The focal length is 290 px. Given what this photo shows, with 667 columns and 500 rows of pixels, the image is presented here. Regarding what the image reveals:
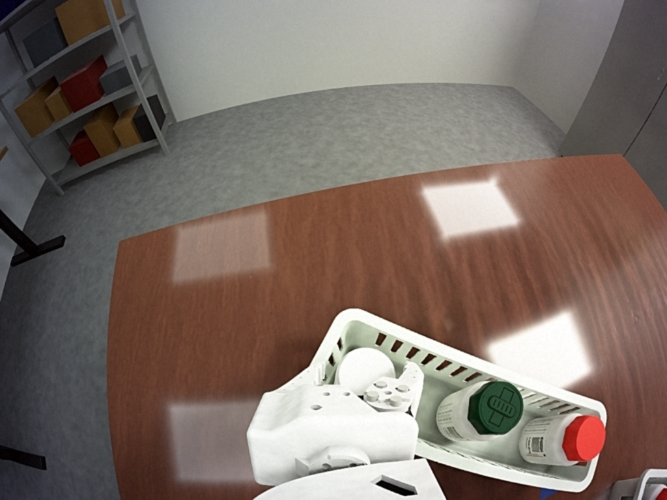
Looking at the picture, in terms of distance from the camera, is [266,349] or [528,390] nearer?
[528,390]

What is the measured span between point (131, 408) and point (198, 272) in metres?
0.166

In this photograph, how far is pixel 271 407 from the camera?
0.110 meters

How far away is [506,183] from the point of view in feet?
1.211

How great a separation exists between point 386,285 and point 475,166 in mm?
243

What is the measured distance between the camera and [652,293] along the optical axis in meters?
0.261

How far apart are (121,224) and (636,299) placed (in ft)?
6.511

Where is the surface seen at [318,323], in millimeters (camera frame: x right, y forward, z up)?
(-14, 268, -68)

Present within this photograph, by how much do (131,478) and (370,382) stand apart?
0.255 metres

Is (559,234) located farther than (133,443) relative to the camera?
Yes

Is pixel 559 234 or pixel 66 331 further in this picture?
pixel 66 331

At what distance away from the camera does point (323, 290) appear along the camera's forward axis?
0.286 metres

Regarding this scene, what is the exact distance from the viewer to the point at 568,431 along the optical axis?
139 mm

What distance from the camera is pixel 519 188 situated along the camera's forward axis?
0.365m

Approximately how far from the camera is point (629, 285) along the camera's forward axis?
272 mm

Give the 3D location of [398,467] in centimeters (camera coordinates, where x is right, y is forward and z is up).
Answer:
(2.2, 8.1, -7.5)

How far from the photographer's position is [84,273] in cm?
118.8
